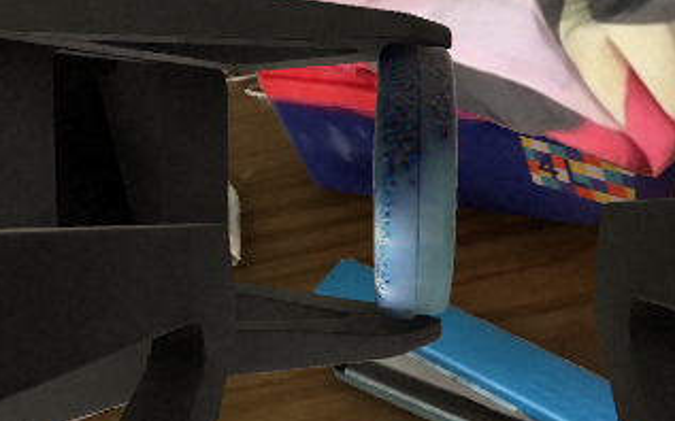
true distance the surface at (667, 60) to the small round tin located at (403, 96) ... 27.3cm
farther from lens, the small round tin located at (403, 96) or the surface at (546, 5) ... The surface at (546, 5)
the surface at (597, 100) depth from viewpoint ... 35.8cm
measured depth of the surface at (667, 60) ... 33.6cm
